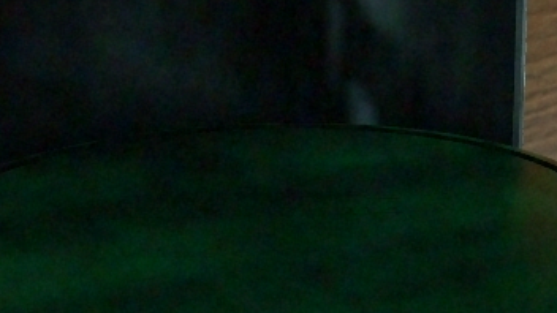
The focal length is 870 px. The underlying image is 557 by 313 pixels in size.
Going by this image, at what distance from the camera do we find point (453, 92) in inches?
4.47

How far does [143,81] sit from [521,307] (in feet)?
0.21

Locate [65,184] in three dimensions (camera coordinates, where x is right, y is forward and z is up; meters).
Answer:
(-0.022, 0.089, -0.003)

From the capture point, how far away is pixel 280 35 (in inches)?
4.49

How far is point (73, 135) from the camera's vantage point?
0.11 metres

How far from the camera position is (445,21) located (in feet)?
0.37

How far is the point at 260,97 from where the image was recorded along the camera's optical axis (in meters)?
0.12

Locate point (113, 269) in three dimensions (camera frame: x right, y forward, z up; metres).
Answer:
(-0.013, 0.066, -0.009)

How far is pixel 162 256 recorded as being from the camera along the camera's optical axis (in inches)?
2.70

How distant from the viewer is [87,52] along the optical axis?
0.10 meters

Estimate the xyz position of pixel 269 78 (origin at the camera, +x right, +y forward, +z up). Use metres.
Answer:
(-0.001, 0.115, 0.010)

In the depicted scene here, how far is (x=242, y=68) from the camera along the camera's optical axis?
113 millimetres

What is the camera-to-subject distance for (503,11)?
0.340 ft
